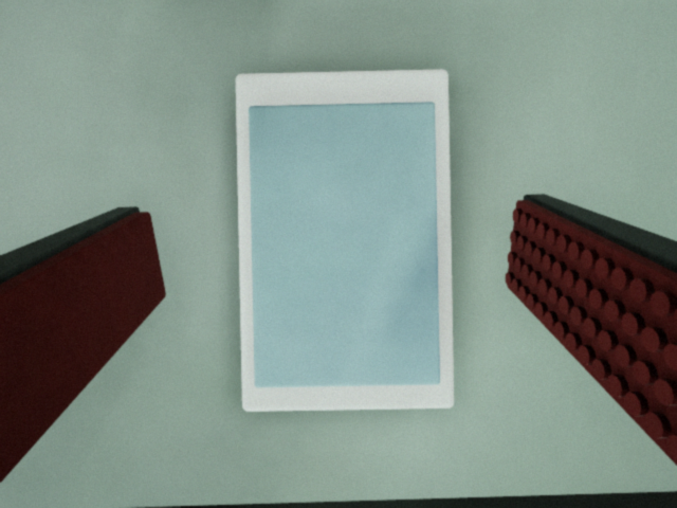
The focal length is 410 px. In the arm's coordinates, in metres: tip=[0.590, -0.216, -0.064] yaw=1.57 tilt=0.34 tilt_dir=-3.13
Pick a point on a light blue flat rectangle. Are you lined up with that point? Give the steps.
Light blue flat rectangle: pixel (318, 212)
Going straight down, the gripper lands at: (334, 236)
Offset right in the picture ≈ -0.004 m
Offset up in the picture ≈ 0.007 m
Picture right, in the arm's axes = (cos(yaw), sin(yaw)) = (cos(1.57), sin(1.57)) = (0.001, 1.000)
Picture up, in the arm's axes = (-sin(yaw), cos(yaw)) = (-1.000, 0.001)
Move = offset right * picture right + offset up * picture up = -0.004 * (0.001, 1.000) + 0.007 * (-1.000, 0.001) = (-0.007, -0.004) m
New position = tip + move = (0.590, -0.216) + (-0.007, -0.004) = (0.583, -0.220) m
Length of the move = sqrt((-0.007)^2 + (-0.004)^2) = 0.008 m
Lined up (within 0.02 m)? 0.008 < 0.02, so yes
